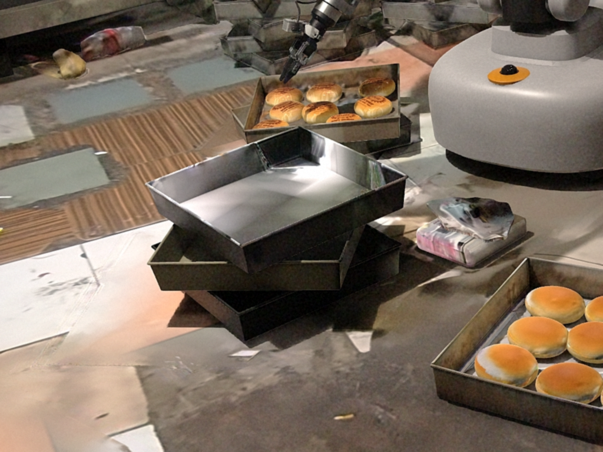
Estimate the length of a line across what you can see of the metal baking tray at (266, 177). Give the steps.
True size ≈ 42.3 cm
Edges: (188, 232), (374, 160)
Size in the image = sqrt((374 - 188)^2 + (232 - 160)^2) = 199 px
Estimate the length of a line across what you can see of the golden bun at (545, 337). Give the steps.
True size ≈ 10.7 cm
Edges: (507, 337), (567, 337)
Size in the image = 567 - 507 = 60 px
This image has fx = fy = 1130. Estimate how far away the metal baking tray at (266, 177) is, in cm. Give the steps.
Depth = focal length * true size / size in the image = 1130 * 42.3 / 199 = 240.2 cm
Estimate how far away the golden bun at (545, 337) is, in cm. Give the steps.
Depth = focal length * true size / size in the image = 1130 * 10.7 / 60 = 201.5 cm
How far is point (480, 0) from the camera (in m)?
2.65
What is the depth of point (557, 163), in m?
2.57
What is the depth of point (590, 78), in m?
2.53
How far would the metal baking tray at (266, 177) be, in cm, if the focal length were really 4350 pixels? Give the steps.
Depth = focal length * true size / size in the image = 4350 * 42.3 / 199 = 924.6 cm
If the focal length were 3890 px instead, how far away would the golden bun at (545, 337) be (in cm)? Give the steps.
Depth = focal length * true size / size in the image = 3890 * 10.7 / 60 = 693.7 cm
